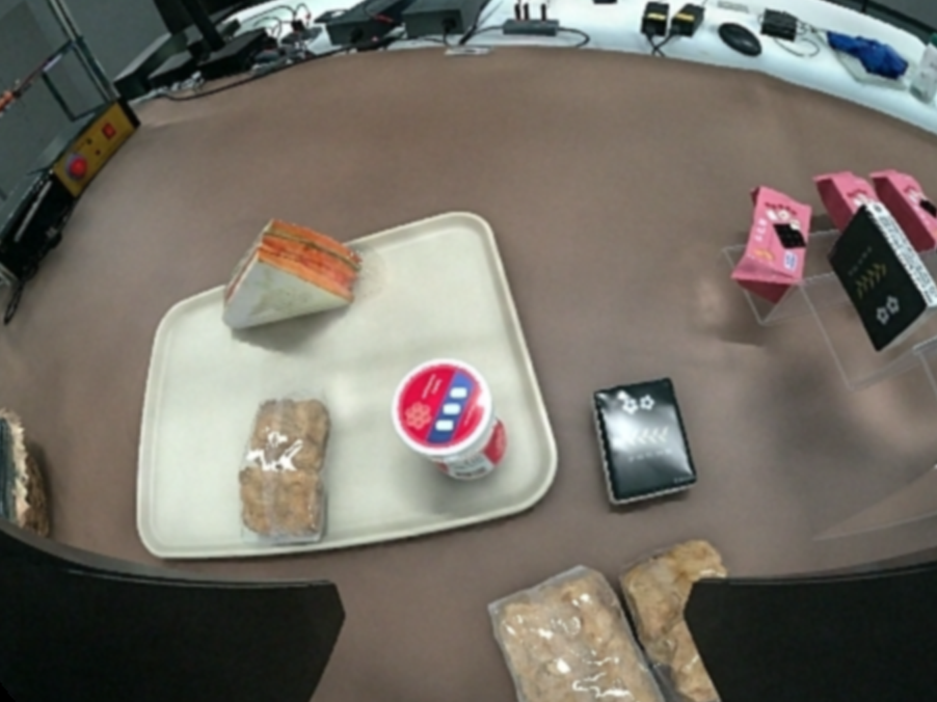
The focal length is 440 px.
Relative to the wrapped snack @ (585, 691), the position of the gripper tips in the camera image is higher.
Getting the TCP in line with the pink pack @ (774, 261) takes 0.19 meters right and 0.06 meters up.
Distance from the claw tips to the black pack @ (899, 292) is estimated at 0.24 meters.
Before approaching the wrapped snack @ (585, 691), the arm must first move 0.04 meters right and 0.15 meters down.
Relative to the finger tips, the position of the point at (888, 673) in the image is lower.
